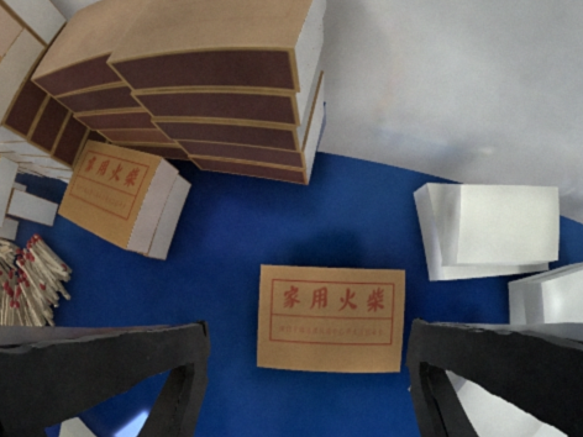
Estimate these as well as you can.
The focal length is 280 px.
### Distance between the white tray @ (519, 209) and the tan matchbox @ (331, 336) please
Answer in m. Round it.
0.08

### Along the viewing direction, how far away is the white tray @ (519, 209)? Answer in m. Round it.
0.08

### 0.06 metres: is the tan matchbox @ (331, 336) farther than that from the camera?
yep

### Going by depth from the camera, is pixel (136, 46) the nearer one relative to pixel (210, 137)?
yep

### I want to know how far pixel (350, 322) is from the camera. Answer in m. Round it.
0.09

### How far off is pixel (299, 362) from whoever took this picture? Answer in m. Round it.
0.09

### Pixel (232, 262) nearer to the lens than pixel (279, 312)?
nope

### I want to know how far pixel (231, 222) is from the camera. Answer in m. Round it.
0.12

